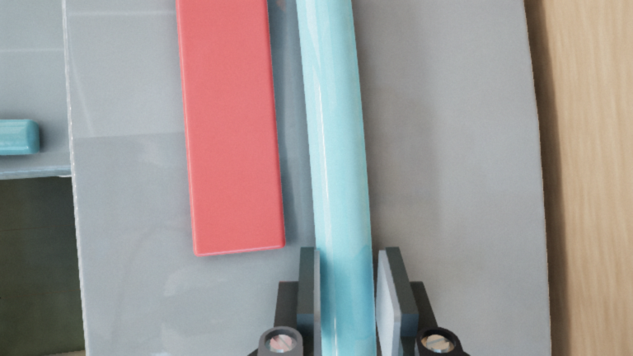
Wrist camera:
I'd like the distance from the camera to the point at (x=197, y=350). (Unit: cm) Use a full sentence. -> Along the camera's viewing axis, the point at (x=197, y=350) is 18.4 cm out.
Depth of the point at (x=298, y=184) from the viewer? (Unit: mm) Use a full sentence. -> The estimated depth of the point at (x=298, y=184) from the camera is 191 mm.
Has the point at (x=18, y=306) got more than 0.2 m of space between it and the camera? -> Yes
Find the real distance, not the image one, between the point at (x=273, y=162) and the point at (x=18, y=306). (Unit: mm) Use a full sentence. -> A string stretched from the point at (x=273, y=162) to the point at (x=18, y=306) would measure 442 mm.
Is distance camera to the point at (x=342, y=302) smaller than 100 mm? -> No
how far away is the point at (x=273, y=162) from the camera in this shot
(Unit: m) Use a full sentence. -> In camera coordinates, the point at (x=273, y=162) has a depth of 0.186 m.
